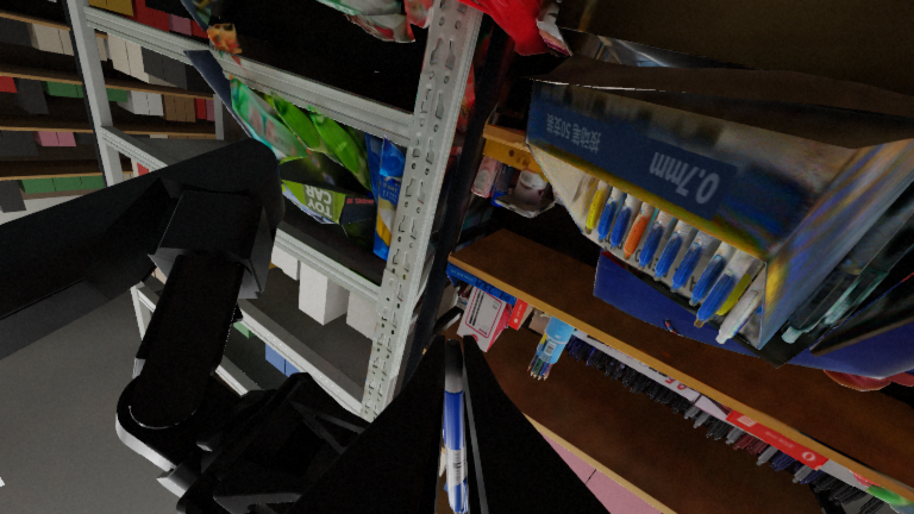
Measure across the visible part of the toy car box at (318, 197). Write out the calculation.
Physical size ≈ 19.4 cm
Edge pixels: (288, 187), (372, 216)
Size in the image = √((372 − 288)² + (216 − 187)²) = 89 px
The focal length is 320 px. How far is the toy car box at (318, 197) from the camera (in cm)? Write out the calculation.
Distance from the camera = focal length × physical size / size in the image = 320 × 19.4 / 89 = 69.8 cm
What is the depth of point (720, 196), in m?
0.14
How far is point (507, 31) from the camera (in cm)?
51.0
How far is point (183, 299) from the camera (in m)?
0.29
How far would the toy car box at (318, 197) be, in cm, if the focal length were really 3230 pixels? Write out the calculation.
Distance from the camera = focal length × physical size / size in the image = 3230 × 19.4 / 89 = 704.1 cm
